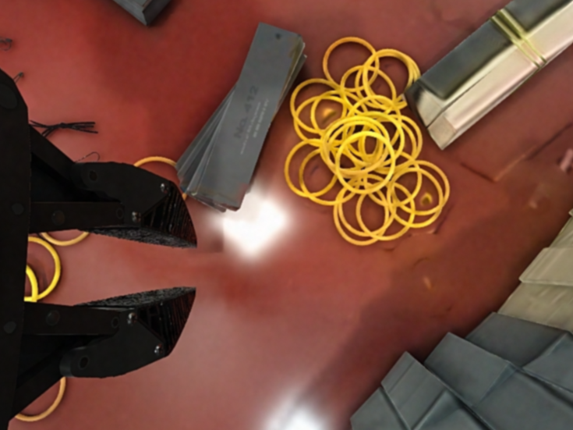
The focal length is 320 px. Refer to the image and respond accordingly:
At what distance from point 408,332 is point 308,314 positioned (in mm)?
77

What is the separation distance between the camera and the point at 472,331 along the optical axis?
8.71 inches

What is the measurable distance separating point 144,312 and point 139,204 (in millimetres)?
44

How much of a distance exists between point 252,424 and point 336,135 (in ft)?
0.732

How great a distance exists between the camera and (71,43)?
0.929ft

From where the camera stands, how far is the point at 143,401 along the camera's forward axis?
23.2 centimetres

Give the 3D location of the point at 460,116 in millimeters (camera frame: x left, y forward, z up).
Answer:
(-121, 220, 67)

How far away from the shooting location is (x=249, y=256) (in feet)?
0.803

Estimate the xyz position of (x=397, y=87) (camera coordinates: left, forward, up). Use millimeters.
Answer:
(-90, 260, 100)

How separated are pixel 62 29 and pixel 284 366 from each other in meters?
0.320

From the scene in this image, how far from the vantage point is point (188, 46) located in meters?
0.277

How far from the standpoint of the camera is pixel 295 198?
0.250m

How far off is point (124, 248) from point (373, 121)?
211mm

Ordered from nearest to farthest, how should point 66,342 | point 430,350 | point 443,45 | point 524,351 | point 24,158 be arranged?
point 24,158 → point 66,342 → point 524,351 → point 430,350 → point 443,45

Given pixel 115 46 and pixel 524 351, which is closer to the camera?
pixel 524 351

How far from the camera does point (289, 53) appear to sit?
23.4cm

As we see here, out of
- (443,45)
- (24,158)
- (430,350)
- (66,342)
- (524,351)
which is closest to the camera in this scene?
(24,158)

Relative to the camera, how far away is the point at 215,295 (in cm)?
24.1

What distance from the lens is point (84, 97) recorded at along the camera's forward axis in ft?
0.901

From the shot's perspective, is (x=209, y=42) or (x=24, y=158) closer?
(x=24, y=158)

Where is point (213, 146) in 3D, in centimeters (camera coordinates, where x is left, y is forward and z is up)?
(4.9, 22.9, 4.6)

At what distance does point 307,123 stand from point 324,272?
11.8cm

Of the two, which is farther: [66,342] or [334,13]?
[334,13]
